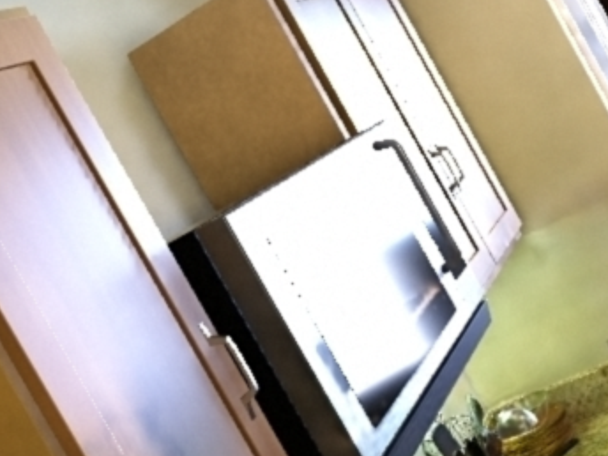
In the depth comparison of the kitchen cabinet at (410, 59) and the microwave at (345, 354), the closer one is the microwave.
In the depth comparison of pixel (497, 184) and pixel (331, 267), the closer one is pixel (331, 267).
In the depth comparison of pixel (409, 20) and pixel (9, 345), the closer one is pixel (9, 345).
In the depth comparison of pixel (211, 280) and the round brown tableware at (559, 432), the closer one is pixel (211, 280).
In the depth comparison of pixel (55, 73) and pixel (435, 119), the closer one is pixel (55, 73).
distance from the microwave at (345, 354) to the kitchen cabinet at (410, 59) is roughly 1.3 m
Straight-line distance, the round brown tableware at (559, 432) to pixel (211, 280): 1.6 m.
